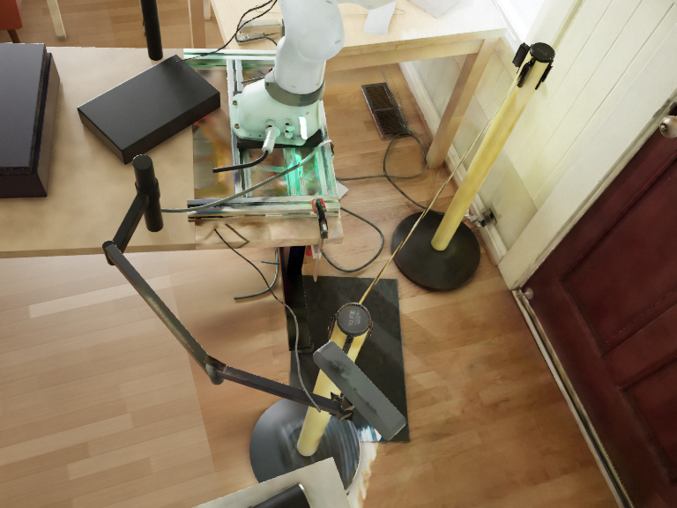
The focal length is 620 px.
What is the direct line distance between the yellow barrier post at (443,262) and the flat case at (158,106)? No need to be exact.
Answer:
126 cm.
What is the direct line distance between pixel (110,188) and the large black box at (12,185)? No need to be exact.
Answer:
20 cm.
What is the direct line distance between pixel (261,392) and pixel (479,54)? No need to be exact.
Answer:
135 cm.
